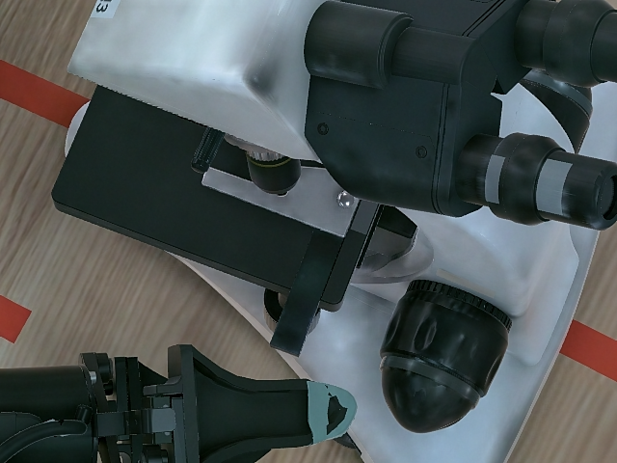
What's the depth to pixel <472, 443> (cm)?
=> about 119.5 cm
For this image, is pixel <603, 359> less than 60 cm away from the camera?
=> no
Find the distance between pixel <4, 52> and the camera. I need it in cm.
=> about 129.4 cm
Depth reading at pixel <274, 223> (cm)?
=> about 108.7 cm
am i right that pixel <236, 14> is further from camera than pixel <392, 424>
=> no
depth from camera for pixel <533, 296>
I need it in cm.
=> about 112.7 cm
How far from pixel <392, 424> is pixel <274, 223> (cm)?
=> about 16.0 cm
